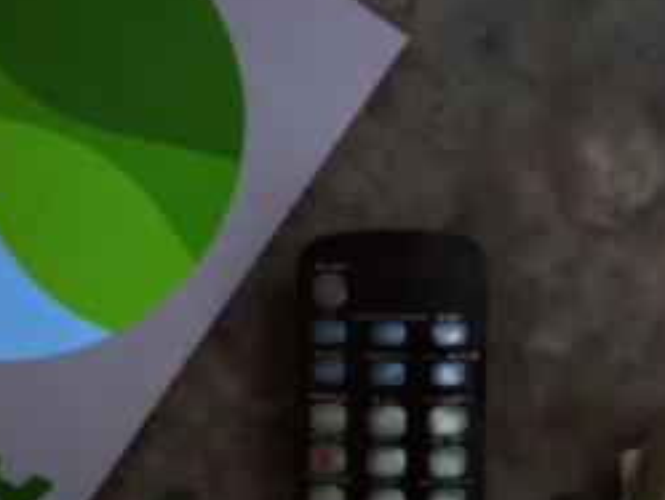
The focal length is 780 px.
### What distance is the black remote control near (412, 469) from the camera at, in cm? Roughly is fine.
Close to 19 cm.

### What distance is pixel (134, 332) from the camera at, in cm? Roughly is fine.
Close to 22 cm.

### What distance is pixel (182, 263) from the camera at, in cm? Roughly is fine.
Close to 21 cm.

